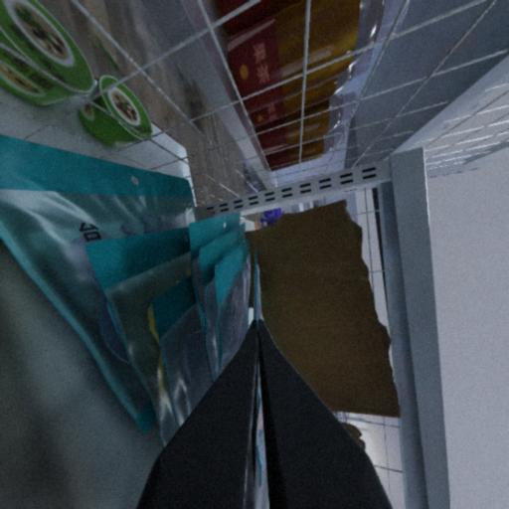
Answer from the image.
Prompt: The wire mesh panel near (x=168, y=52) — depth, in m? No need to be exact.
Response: 0.11 meters.

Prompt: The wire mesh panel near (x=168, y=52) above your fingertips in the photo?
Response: Yes.

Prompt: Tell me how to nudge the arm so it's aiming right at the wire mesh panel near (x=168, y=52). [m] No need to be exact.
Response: 0.07 meters to the left, 0.19 meters up.

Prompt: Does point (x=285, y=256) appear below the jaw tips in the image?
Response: No.

